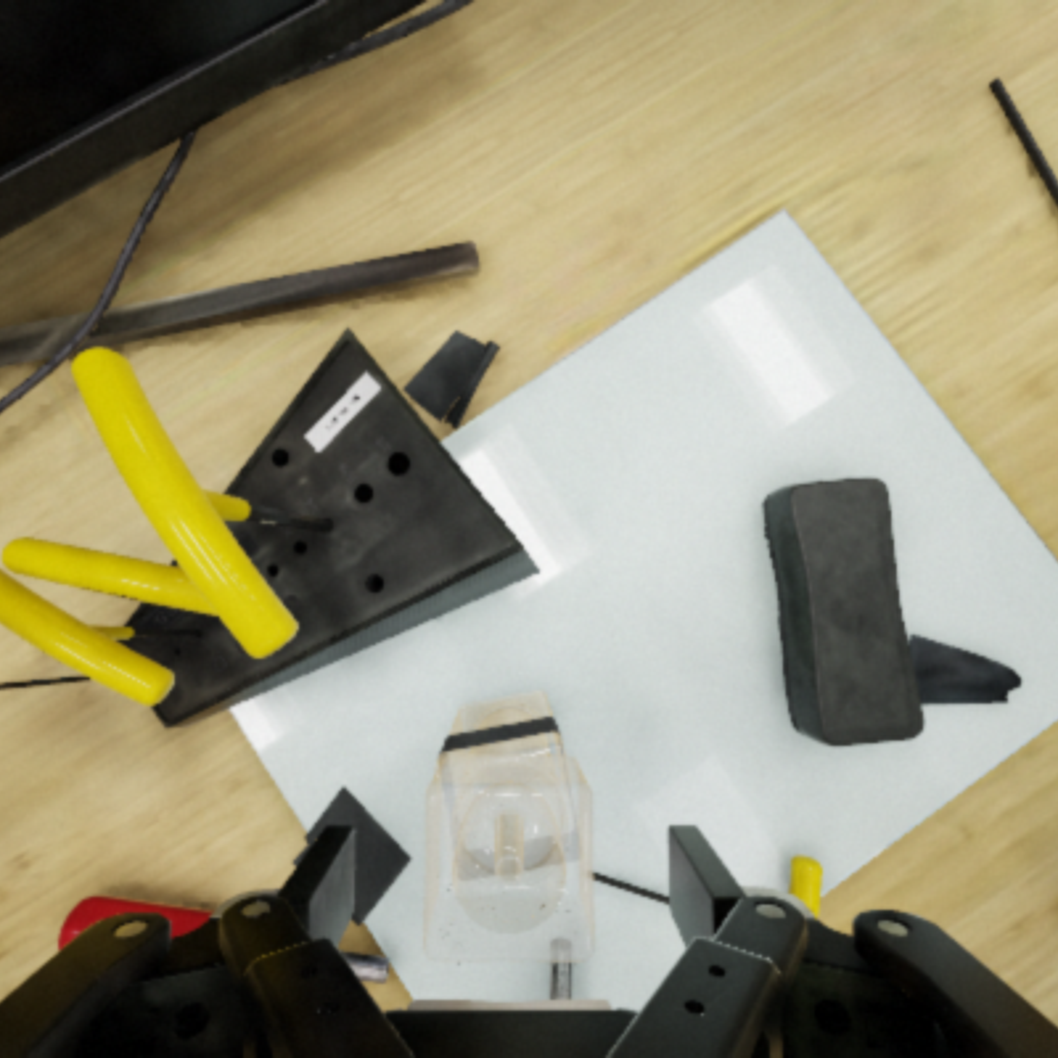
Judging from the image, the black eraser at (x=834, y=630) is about 12 centimeters long.
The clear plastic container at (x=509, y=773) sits 18 centimeters from the camera.
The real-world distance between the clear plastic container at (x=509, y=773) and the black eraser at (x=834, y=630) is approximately 19 centimeters.
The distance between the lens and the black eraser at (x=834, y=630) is 29 centimeters.
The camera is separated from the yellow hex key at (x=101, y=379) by 17 centimeters.
